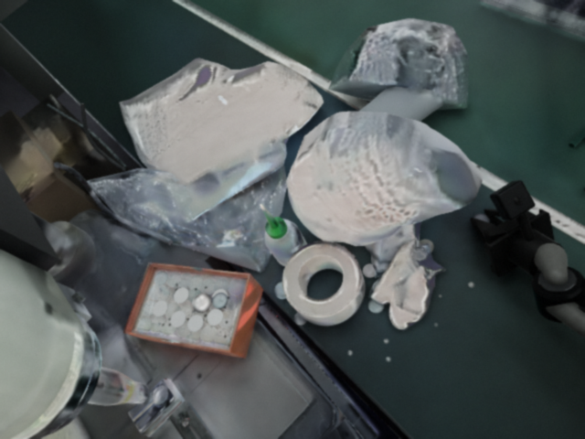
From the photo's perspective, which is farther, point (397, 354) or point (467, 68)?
point (467, 68)

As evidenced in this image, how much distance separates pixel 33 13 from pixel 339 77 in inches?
46.83

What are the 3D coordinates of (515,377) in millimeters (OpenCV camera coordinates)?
(315, 222, 617)

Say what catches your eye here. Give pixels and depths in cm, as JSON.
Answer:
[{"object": "white tape roll", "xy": [311, 262], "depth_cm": 72.9}, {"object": "large white bag", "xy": [360, 189], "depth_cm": 62.0}, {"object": "crumpled white tissue", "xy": [402, 284], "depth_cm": 69.0}]

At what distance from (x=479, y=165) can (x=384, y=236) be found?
10.20 inches

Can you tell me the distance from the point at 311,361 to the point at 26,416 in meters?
0.448

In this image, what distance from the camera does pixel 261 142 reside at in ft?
2.861

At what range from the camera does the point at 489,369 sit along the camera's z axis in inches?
24.80

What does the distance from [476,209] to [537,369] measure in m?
0.264

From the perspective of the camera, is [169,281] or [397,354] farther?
[169,281]

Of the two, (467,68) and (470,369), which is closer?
(470,369)

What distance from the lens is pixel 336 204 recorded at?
631 millimetres

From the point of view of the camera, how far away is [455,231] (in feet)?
2.416

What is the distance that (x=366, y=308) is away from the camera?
0.716 meters

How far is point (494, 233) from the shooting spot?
644 mm

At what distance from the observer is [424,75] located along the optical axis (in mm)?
784

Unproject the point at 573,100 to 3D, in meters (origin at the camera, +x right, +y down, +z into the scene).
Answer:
(0.508, -0.216, 0.791)

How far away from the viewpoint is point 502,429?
0.594 metres
